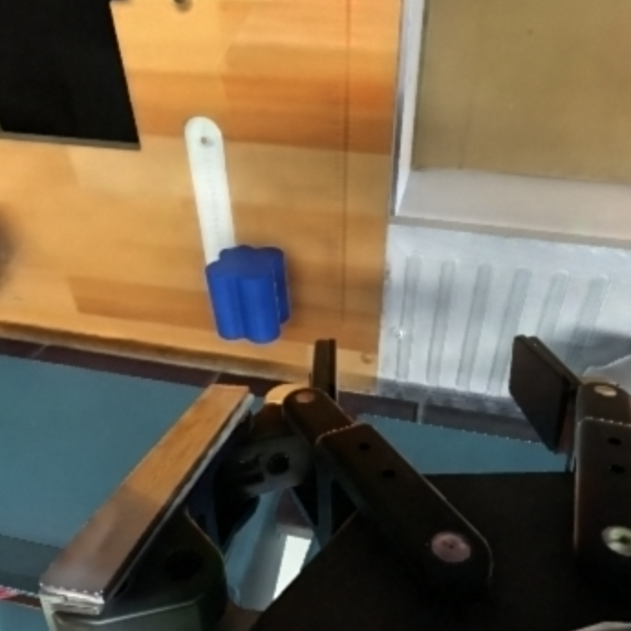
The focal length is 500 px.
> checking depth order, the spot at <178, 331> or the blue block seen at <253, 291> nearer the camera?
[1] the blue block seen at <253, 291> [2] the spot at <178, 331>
1
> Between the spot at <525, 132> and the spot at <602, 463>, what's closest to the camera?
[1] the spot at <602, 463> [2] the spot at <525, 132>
1
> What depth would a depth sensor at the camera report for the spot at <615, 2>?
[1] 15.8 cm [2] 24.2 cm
2
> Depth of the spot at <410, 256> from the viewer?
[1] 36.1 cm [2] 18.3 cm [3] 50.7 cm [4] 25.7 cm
4
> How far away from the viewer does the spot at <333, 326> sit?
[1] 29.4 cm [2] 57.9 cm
1
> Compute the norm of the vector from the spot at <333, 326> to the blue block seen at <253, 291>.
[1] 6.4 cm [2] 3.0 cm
1
